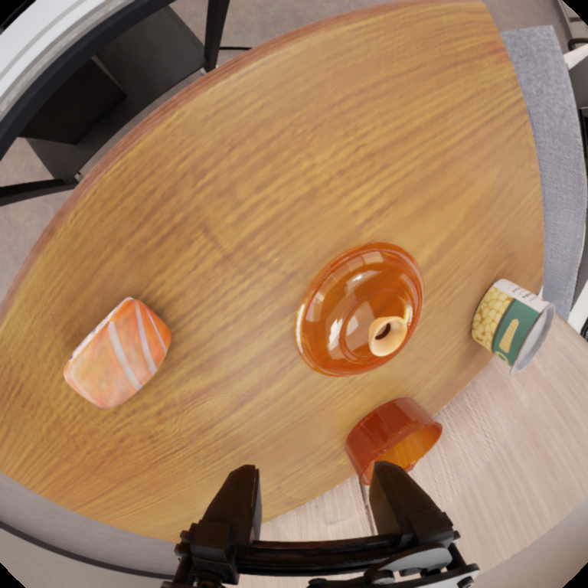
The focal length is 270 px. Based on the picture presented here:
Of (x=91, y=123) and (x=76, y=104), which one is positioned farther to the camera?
(x=91, y=123)

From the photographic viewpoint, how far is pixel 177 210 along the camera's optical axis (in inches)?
4.05

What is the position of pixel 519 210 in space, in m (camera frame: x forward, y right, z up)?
(0.174, 0.196, 0.073)

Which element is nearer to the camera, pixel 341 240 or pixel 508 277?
pixel 341 240

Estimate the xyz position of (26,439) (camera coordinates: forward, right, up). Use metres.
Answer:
(0.116, -0.205, -0.112)

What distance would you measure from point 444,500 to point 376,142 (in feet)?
1.004

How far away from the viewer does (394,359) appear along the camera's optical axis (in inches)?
7.36

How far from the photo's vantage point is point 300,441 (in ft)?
0.638

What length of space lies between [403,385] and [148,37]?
81.7cm

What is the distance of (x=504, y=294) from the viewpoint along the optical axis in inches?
7.13

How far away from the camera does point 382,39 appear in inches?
3.60

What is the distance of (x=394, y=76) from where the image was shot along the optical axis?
4.05 inches

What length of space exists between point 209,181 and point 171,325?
69 millimetres

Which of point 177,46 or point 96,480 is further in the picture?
point 177,46

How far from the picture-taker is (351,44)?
9.0cm

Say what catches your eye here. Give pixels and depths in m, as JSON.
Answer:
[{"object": "salmon sushi", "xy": [92, 367], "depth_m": 0.084}, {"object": "corn can", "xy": [505, 311], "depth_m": 0.173}, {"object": "reddish-brown pot", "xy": [401, 417], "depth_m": 0.188}, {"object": "orange transparent lid", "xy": [332, 338], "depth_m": 0.136}]

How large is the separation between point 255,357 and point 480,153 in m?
0.195

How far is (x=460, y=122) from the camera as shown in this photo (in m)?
0.124
